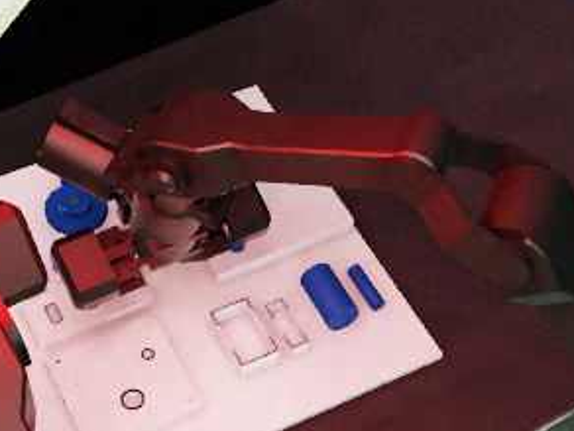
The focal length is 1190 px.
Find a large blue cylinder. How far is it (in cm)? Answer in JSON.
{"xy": [327, 292], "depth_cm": 111.1}
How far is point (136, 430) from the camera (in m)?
1.054
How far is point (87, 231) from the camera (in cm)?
100.9
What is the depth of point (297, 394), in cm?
108.9
